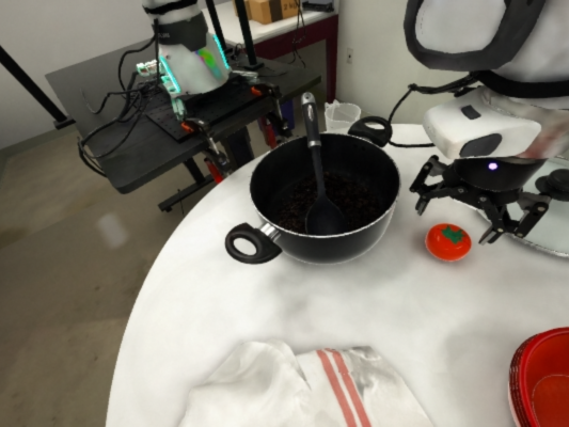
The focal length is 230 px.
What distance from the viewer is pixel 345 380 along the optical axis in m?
0.266

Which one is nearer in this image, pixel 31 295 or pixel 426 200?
pixel 426 200

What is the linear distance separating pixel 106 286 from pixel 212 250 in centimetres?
124.5

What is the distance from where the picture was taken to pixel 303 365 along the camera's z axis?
263 millimetres

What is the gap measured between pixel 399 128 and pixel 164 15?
59.1cm

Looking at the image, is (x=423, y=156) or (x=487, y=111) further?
(x=423, y=156)

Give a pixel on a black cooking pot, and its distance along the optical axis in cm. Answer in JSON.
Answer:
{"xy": [365, 152], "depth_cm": 43.8}

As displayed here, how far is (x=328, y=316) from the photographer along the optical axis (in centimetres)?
34.3

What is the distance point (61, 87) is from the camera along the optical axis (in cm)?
95.2

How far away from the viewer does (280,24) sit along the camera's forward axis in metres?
1.539

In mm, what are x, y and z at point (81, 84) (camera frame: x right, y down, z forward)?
(-786, -501, 930)

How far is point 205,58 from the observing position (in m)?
0.557

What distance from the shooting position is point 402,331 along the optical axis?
31.6 centimetres

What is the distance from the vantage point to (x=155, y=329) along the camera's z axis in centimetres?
37.4

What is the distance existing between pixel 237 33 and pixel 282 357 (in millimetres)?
1876

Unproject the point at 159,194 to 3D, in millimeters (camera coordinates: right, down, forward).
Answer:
(-913, -137, 1742)

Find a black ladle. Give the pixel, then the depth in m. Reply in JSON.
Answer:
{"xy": [318, 221], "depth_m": 0.431}

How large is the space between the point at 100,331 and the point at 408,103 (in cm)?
217.6

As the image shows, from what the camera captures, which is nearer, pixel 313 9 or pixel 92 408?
pixel 92 408
